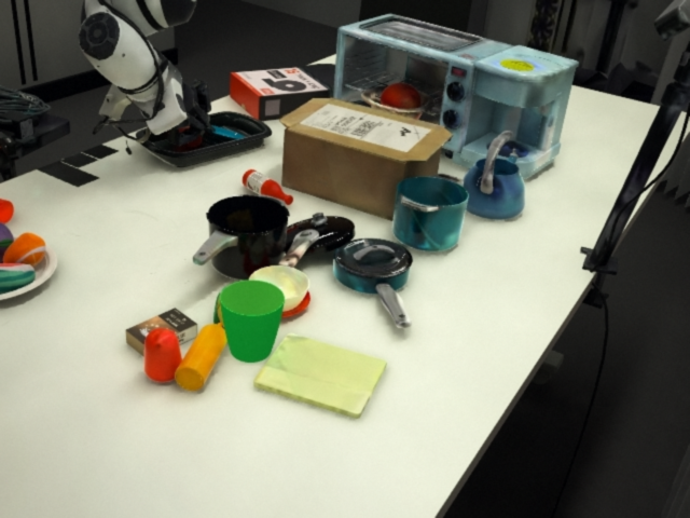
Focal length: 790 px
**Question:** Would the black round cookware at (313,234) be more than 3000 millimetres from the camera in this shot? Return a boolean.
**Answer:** false

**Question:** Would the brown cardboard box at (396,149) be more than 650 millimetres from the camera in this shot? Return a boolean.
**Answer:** true

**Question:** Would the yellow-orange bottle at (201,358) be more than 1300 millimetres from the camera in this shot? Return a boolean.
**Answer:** false

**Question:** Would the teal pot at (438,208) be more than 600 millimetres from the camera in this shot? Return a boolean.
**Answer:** true

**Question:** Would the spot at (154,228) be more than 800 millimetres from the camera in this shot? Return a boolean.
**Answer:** true

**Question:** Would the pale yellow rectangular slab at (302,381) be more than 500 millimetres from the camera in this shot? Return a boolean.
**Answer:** true

